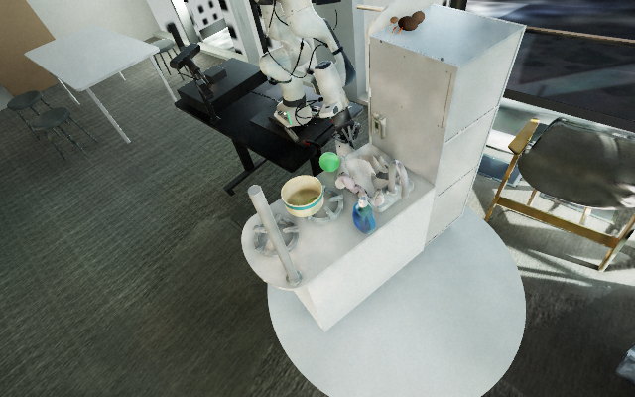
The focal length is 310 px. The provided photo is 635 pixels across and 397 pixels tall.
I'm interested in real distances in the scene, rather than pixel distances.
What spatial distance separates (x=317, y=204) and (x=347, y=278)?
24.9 cm

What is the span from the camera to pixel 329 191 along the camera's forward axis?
993 millimetres

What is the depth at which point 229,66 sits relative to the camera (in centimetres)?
215.5

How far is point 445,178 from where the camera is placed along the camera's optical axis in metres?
1.001

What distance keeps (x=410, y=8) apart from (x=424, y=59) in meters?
0.251

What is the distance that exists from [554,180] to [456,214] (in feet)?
2.995

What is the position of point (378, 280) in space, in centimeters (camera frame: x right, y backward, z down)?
(22.1, -113.1, 29.6)

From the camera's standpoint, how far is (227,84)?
1990 mm

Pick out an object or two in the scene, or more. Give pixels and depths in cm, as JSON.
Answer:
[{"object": "cream pot", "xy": [303, 193], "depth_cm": 98.2}, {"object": "chair", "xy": [584, 158], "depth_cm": 144.7}, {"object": "blue bottle", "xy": [363, 222], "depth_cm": 84.0}, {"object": "grey cloth towel", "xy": [363, 176], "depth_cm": 97.6}]

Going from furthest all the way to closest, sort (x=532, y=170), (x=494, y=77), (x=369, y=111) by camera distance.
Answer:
(x=532, y=170) → (x=369, y=111) → (x=494, y=77)

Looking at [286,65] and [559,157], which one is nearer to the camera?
[286,65]

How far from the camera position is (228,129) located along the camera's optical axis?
183.1cm

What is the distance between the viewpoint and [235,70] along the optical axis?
6.875 feet

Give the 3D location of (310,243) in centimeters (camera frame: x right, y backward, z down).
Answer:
(-2.1, -89.0, 12.9)

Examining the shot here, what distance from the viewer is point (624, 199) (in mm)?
1608

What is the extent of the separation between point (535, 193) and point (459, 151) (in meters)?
1.498

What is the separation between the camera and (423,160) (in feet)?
3.089
